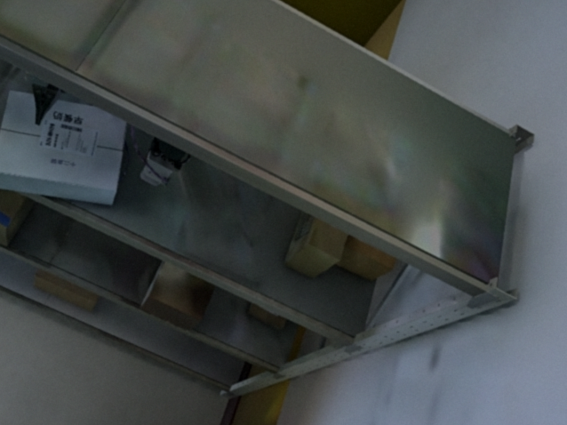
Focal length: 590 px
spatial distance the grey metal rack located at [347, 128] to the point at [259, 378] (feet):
4
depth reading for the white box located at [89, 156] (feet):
5
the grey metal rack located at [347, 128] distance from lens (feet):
4
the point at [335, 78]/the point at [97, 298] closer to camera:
point at [335, 78]
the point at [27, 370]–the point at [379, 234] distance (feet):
6
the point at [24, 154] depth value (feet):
4
